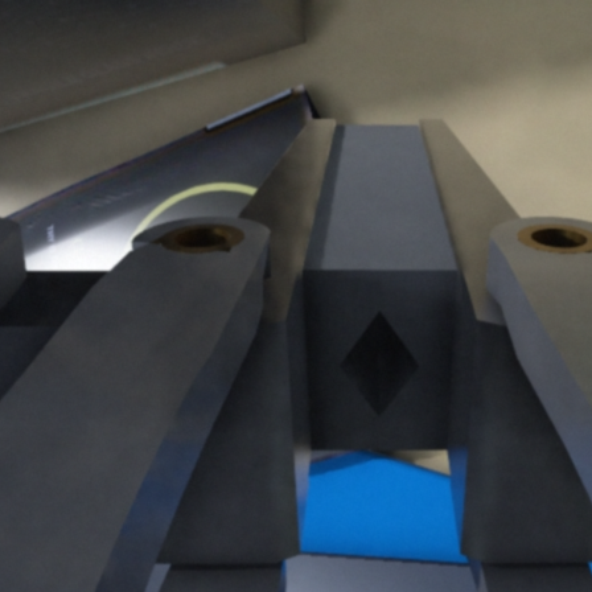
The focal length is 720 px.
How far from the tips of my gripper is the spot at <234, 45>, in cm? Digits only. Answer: 8.1
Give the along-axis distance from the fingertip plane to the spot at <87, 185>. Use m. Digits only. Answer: 0.073
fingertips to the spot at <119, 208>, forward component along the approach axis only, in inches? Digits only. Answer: 2.4
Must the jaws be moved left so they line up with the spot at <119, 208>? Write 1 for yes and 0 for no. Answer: 1
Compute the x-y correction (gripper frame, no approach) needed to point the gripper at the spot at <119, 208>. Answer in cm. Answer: 6.6 left, then 2.3 down
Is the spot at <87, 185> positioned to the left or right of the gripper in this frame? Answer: left
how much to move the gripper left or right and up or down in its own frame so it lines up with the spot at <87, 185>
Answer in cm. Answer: 7.7 left, then 2.1 down
